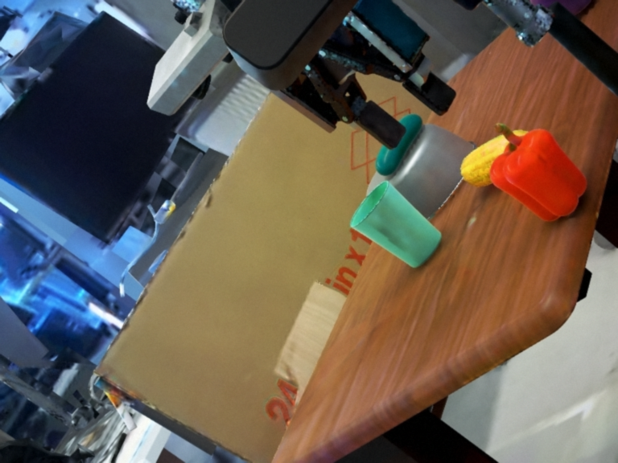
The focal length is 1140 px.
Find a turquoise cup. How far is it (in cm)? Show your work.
Pixel: (407, 225)
Edge pixels: (382, 246), (413, 207)
Apparent size = √((413 − 382)² + (246 − 207)²) = 50 px
Real size ≈ 4.3 cm
Distance from the camera = focal length × real size / apparent size = 1140 × 4.3 / 50 = 98.0 cm
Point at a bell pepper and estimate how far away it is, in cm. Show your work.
Pixel: (517, 174)
Edge pixels: (513, 197), (555, 139)
Apparent size = √((555 − 513)² + (197 − 139)²) = 72 px
Real size ≈ 4.8 cm
Distance from the camera = focal length × real size / apparent size = 1140 × 4.8 / 72 = 76.0 cm
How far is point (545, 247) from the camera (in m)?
0.771
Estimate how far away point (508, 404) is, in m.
2.485
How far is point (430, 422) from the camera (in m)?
0.929
